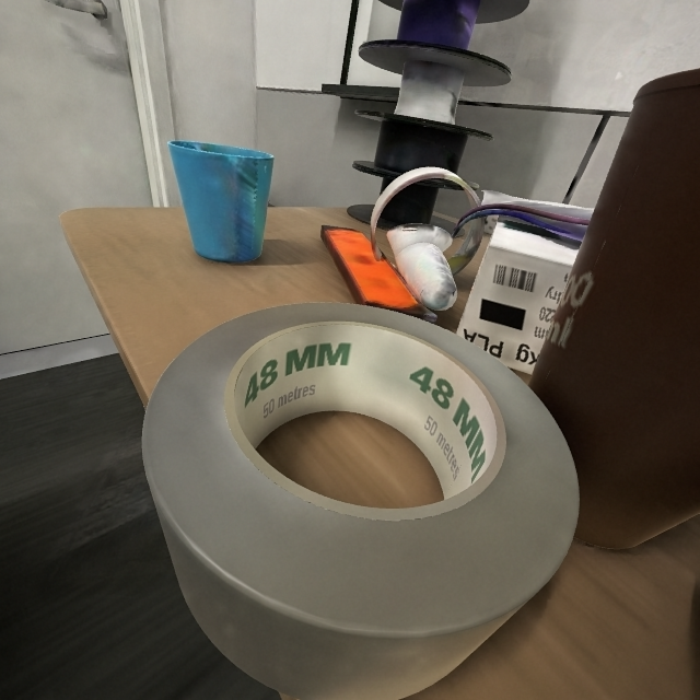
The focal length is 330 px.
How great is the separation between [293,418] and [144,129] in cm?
132.1

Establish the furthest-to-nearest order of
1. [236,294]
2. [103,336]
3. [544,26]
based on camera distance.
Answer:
1. [103,336]
2. [544,26]
3. [236,294]

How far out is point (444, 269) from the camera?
0.756ft

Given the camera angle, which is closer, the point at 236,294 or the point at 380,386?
the point at 380,386

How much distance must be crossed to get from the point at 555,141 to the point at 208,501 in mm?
697

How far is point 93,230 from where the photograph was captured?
0.303 m

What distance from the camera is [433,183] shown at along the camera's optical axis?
0.436 metres

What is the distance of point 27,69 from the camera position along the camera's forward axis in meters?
0.879

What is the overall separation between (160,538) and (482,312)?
2.902 feet

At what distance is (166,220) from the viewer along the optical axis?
361 millimetres

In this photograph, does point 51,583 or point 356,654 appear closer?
point 356,654

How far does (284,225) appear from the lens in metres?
0.416

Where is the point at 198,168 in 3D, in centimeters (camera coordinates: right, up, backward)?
(-10.8, 12.9, -23.4)

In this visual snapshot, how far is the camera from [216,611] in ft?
0.209

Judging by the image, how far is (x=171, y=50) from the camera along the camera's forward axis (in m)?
0.945

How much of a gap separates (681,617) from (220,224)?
0.316 metres

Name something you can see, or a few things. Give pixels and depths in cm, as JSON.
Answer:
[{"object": "small blue cup", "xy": [213, 217], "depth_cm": 25.6}, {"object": "white handle", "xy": [428, 261], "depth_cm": 23.5}, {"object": "filament spool", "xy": [421, 149], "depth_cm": 44.4}]

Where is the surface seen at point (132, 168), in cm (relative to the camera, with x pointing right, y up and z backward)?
(-74.0, 61.7, -112.1)
